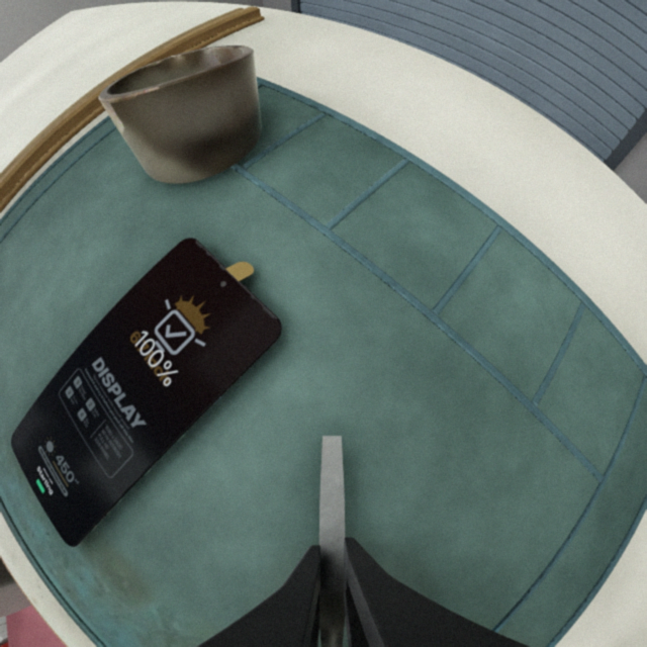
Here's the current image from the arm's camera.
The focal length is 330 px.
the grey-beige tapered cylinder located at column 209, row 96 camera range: 12.9 cm.
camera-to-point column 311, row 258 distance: 15.8 cm.
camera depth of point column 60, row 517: 10.8 cm.
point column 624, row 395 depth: 13.2 cm.
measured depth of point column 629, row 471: 11.8 cm.
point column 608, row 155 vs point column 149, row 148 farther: Point column 608, row 155.
